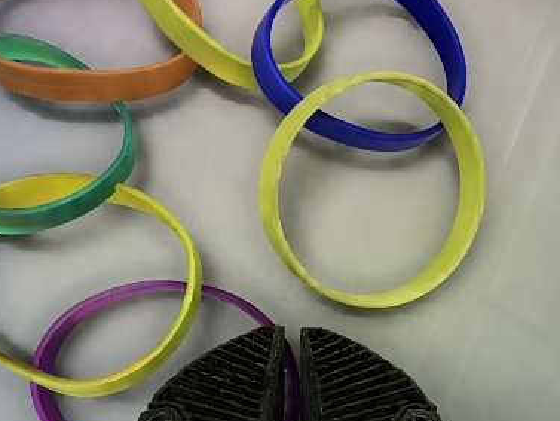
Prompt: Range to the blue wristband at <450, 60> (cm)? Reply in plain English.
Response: Looks like 19.2 cm.

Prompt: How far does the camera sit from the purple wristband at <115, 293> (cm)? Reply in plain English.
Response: The camera is 16.6 cm from the purple wristband at <115, 293>.

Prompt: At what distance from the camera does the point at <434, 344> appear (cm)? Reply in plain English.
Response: I'd say 17.4 cm.

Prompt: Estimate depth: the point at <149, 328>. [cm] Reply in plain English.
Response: Close to 17.6 cm.

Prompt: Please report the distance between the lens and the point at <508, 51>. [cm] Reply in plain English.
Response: About 20.0 cm.

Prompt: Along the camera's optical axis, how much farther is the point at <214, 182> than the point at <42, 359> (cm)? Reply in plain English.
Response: That's about 2.6 cm.

